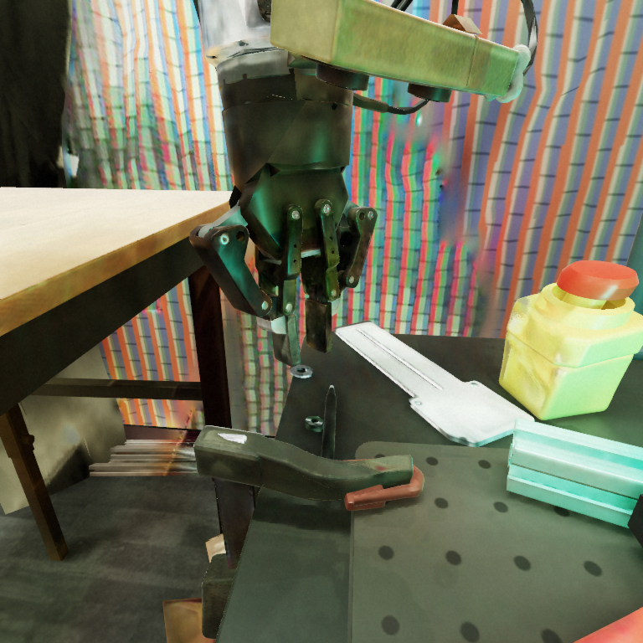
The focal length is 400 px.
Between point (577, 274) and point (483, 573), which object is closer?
point (483, 573)

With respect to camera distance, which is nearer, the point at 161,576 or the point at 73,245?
the point at 73,245

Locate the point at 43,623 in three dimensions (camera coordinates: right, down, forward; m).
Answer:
(-0.584, 0.634, 0.846)

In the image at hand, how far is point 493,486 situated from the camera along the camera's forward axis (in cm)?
18.6

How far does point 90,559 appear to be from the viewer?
97.5 centimetres

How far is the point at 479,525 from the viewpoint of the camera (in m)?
0.167

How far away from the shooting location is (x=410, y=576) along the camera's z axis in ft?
0.482

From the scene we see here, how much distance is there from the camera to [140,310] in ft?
1.337

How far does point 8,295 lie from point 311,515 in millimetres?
191

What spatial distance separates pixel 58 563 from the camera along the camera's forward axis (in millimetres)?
967

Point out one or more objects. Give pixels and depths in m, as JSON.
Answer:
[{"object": "stylus", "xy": [331, 424], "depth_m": 0.235}, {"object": "white bracket", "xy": [481, 410], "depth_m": 0.252}]

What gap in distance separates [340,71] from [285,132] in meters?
0.061

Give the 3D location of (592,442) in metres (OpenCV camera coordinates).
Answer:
(0.116, 0.052, 0.172)

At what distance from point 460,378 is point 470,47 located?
204 mm

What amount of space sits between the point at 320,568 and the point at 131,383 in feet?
2.242

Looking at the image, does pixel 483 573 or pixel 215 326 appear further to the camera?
pixel 215 326

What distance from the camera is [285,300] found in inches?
9.90

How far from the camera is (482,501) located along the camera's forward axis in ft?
0.583
